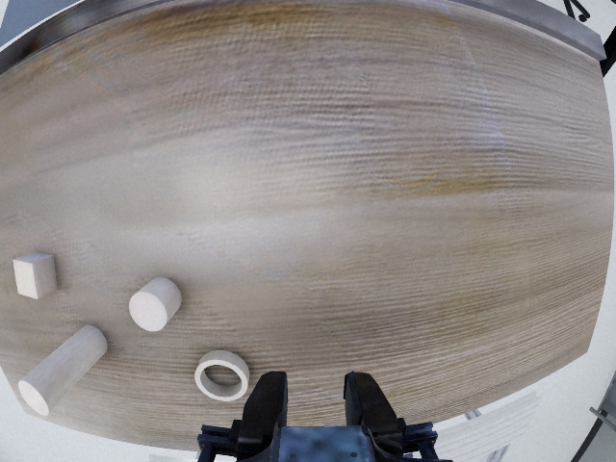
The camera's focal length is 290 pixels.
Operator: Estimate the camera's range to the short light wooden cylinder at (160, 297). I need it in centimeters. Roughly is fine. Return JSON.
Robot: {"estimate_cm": 17}
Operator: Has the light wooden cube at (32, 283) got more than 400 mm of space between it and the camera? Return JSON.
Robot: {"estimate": false}
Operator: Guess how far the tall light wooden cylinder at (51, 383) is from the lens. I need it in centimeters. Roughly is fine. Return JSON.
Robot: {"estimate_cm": 12}
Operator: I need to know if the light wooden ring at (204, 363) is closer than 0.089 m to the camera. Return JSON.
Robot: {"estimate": false}
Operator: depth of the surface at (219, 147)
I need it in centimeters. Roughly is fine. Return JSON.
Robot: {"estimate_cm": 18}
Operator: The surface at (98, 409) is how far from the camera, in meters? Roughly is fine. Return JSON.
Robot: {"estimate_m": 0.21}
